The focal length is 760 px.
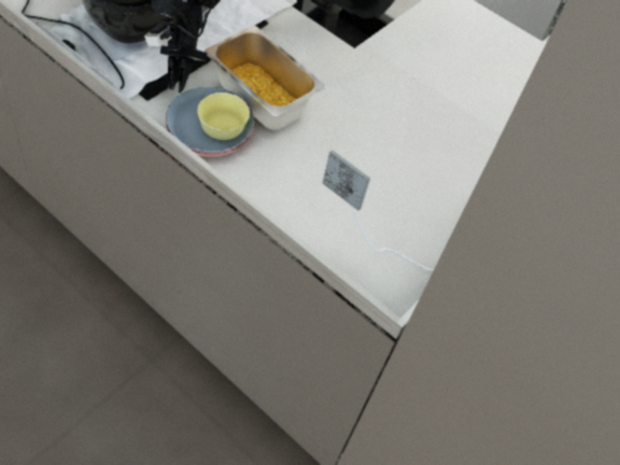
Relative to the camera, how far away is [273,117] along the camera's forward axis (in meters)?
1.723

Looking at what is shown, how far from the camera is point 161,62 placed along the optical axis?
1847 mm

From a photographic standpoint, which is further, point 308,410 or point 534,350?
point 308,410

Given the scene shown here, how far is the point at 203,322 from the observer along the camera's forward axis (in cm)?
215.6

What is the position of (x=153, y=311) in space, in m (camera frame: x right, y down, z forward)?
(-0.496, 0.251, 2.386)

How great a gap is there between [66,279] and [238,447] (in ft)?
2.559

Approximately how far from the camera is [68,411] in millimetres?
2163

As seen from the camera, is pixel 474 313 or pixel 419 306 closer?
pixel 474 313

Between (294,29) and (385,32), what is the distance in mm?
245

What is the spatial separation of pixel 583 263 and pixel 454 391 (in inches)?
19.52

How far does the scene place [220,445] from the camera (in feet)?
7.118

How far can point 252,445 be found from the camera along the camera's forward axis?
2.183 meters

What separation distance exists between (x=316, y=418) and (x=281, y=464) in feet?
0.848

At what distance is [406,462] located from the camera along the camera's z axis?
178.4 centimetres

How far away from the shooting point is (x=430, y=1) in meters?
2.131

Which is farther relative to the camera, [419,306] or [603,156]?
[419,306]

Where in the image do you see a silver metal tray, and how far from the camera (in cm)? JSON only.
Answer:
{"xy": [292, 76], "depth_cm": 179.9}

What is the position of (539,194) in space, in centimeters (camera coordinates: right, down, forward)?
(30.6, -5.1, 103.1)
